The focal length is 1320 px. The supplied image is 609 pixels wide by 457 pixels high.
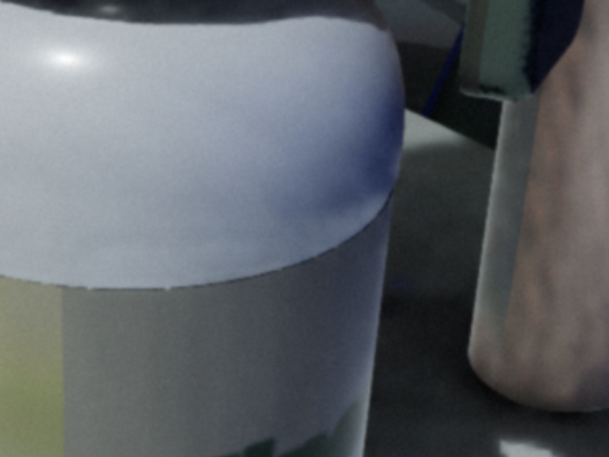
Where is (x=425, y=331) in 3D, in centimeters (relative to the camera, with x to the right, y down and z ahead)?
(2.0, 1.7, 22.3)

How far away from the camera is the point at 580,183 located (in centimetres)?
18.3

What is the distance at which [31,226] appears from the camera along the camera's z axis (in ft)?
0.355

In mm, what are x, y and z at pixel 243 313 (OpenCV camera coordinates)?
(-5, 7, 116)

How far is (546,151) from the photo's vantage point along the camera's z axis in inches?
7.22

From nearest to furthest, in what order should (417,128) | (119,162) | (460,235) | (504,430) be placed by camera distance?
(119,162) < (504,430) < (460,235) < (417,128)

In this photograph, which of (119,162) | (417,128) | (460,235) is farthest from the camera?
(417,128)

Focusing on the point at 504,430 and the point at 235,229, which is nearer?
the point at 235,229

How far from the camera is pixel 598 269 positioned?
7.49 inches

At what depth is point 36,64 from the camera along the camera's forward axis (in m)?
0.107

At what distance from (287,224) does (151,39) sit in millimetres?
20

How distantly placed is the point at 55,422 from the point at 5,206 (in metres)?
0.022

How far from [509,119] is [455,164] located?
95mm

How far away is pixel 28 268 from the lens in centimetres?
11.0

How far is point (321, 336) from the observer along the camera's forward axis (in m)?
0.124

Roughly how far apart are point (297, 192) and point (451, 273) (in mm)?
132

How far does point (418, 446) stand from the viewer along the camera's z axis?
195mm

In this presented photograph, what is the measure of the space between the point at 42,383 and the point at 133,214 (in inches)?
0.76

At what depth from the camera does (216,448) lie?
122 millimetres

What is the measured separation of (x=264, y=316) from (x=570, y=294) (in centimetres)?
8.6

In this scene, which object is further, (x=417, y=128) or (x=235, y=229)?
(x=417, y=128)

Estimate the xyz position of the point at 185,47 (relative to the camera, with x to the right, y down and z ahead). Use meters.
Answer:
(-0.010, -0.015, 0.109)
